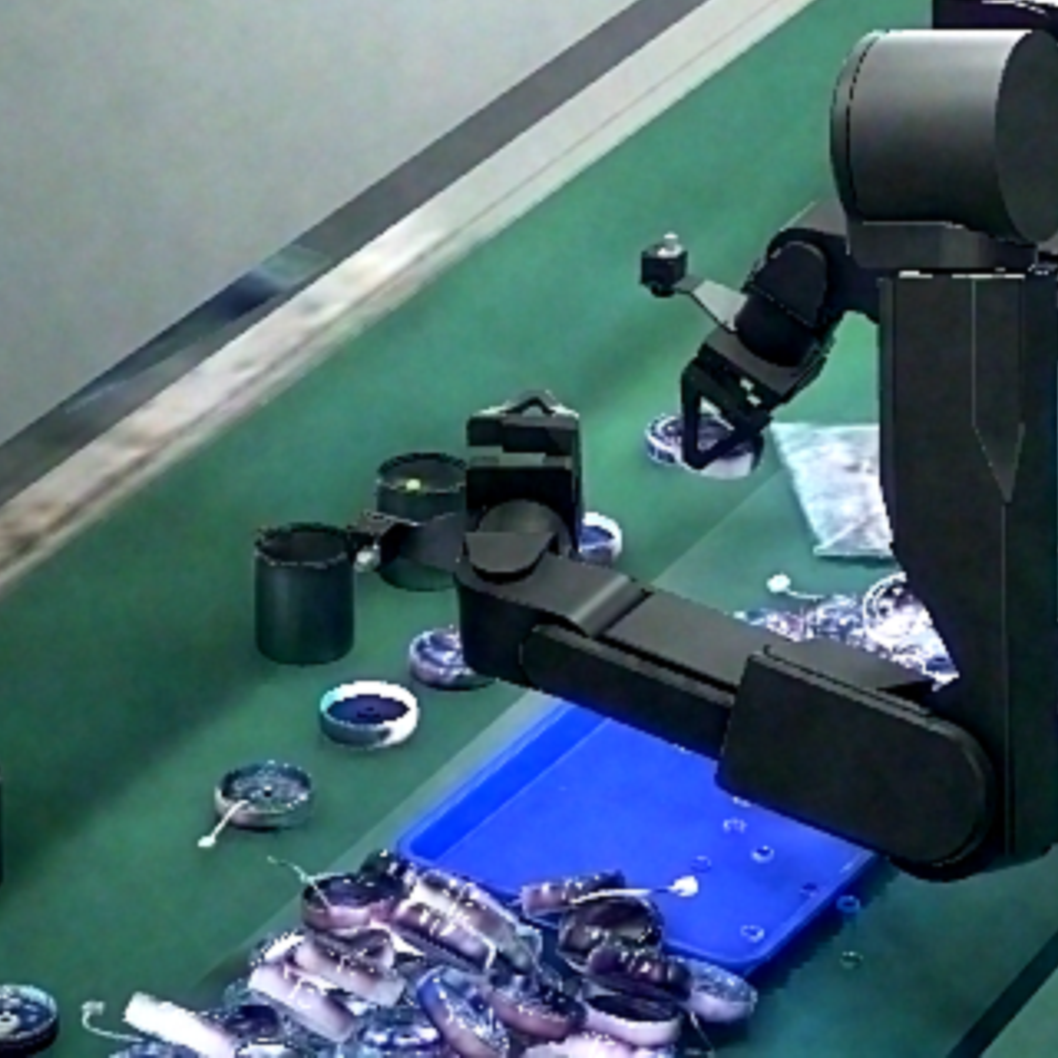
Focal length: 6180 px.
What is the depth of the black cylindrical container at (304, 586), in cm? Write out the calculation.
Actual size ≈ 9.8 cm
Edges: (302, 522), (307, 664)
Apparent size = √((307 - 302)² + (664 - 522)²) = 142 px
Distance from the camera = focal length · actual size / apparent size = 6180 · 9.8 / 142 = 426.5 cm
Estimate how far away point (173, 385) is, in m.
4.522
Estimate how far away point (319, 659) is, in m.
4.121
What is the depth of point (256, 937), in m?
3.780
